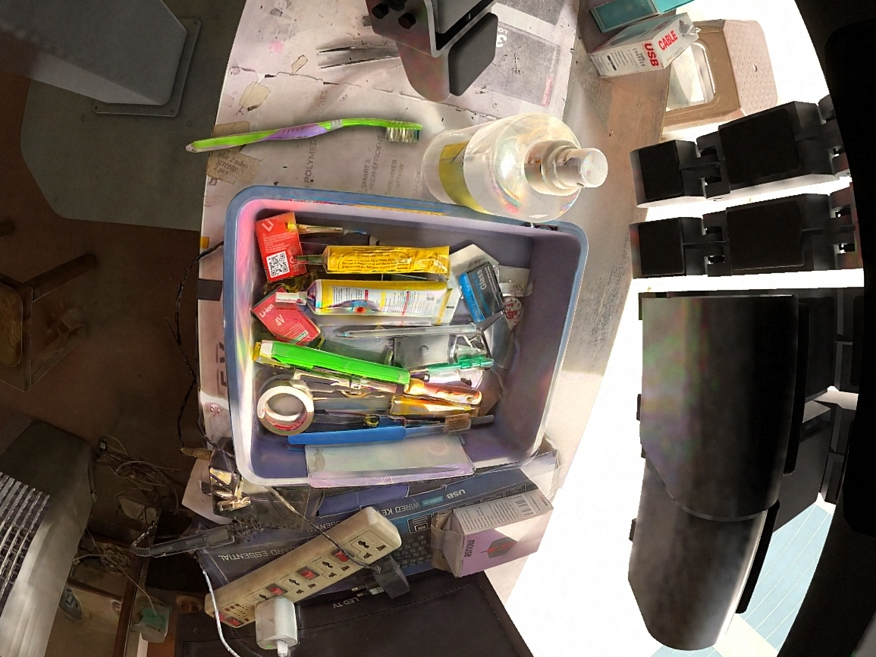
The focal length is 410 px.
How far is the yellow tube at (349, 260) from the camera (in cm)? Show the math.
Actual size ≈ 12.6 cm
Edge pixels: (296, 260), (448, 260)
Size in pixels = 448 - 296 = 152 px
Distance from the camera = focal length * actual size / size in pixels = 410 * 12.6 / 152 = 34.0 cm
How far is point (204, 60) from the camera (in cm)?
51.6
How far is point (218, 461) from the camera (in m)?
0.301
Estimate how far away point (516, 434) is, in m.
0.408
